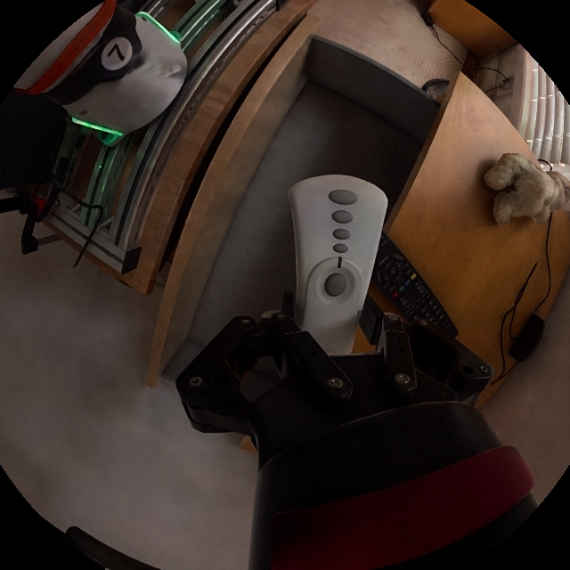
> Is the white fluffy toy @ (507, 171) less than 30 inches from where the fingers end? Return JSON.
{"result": true}
